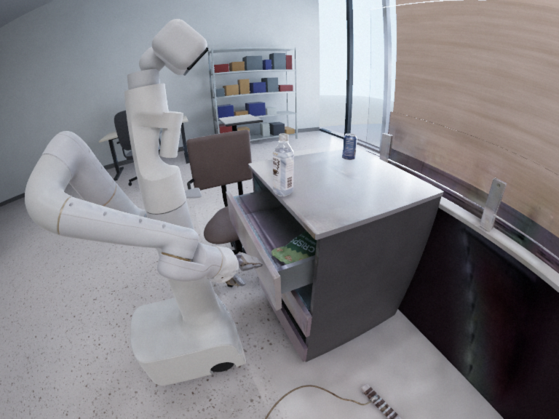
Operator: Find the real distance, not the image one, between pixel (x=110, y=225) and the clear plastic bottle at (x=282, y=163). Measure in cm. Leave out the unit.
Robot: 51.4
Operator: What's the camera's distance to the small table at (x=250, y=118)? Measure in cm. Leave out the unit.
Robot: 165.2
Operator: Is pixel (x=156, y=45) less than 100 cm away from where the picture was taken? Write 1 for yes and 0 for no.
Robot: 1
